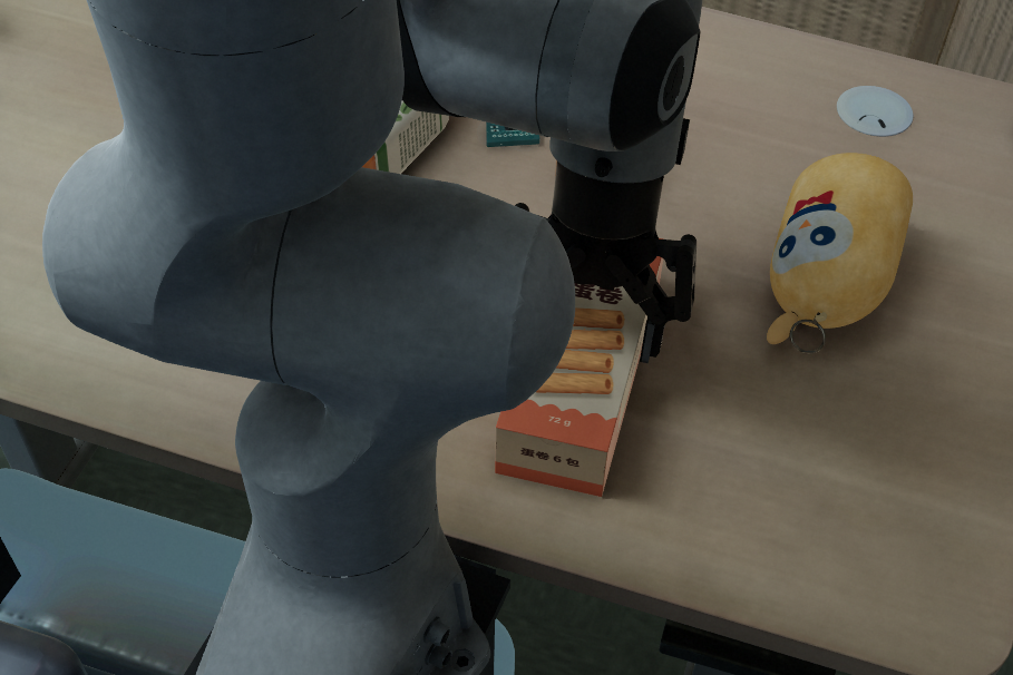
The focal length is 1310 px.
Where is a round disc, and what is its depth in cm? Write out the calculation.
Location: (888, 107)
Edge pixels: (836, 101), (912, 120)
Apparent span = √((912 − 836)² + (120 − 101)²) = 78 px
Actual span ≈ 7.4 cm
Depth = focal length × actual span / apparent span = 1310 × 7.4 / 78 = 124.3 cm
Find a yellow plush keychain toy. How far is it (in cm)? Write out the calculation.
Location: (840, 226)
Edge pixels: (776, 237), (896, 269)
Apparent span = √((896 − 776)² + (269 − 237)²) = 124 px
Actual span ≈ 10.0 cm
Depth = focal length × actual span / apparent span = 1310 × 10.0 / 124 = 105.6 cm
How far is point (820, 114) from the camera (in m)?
1.257
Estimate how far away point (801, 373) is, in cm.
105.6
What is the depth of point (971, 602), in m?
0.935
